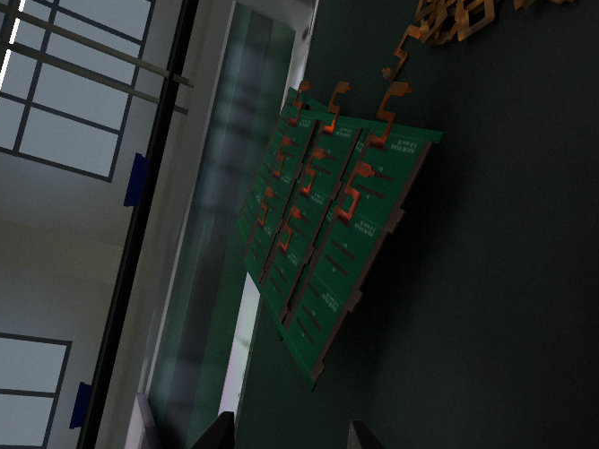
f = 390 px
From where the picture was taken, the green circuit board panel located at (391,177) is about six inches away.
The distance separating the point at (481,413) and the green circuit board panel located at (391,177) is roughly four inches.
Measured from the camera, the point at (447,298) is six inches away.
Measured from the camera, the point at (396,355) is seven inches away.
